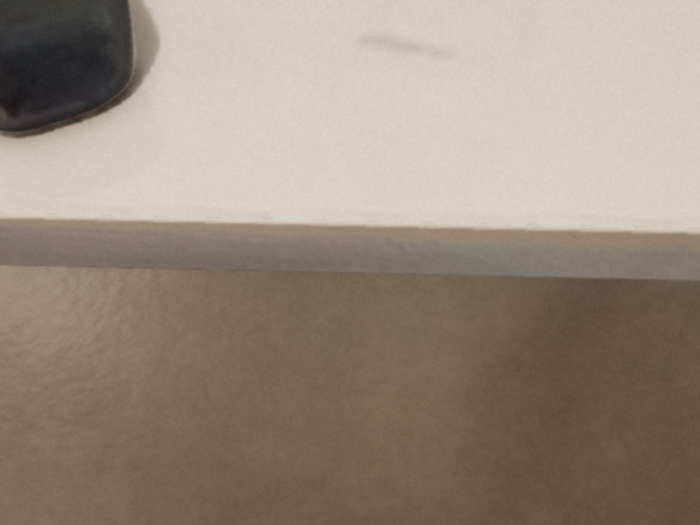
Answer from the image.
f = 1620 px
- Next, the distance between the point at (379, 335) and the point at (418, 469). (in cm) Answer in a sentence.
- The direct distance between the point at (379, 335) and the point at (418, 469) works out to 11.8 centimetres.
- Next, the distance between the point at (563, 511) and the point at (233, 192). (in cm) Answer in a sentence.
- The direct distance between the point at (563, 511) and the point at (233, 192) works out to 83.5 centimetres.
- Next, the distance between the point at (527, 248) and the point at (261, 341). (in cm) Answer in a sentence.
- The direct distance between the point at (527, 248) and the point at (261, 341) works out to 86.7 centimetres.
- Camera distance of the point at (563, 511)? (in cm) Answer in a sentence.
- The scene depth at the point at (563, 511) is 116.9 centimetres.
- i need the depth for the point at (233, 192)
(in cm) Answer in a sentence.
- The point at (233, 192) is at a depth of 37.8 centimetres.
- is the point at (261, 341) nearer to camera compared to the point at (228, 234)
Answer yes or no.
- no
